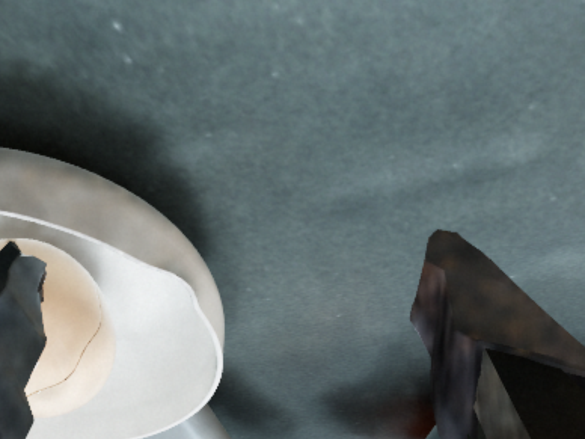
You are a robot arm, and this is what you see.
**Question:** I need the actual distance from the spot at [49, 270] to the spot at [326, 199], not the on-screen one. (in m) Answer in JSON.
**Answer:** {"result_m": 0.071}

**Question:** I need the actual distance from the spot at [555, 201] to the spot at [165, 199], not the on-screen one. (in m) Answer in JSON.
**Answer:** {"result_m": 0.099}

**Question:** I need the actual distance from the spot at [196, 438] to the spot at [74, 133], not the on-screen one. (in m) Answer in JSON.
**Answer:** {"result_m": 0.107}

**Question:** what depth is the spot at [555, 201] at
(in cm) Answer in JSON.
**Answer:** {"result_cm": 21.3}

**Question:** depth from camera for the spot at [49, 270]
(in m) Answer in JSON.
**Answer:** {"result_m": 0.207}

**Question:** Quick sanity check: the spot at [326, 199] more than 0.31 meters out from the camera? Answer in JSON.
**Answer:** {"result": false}

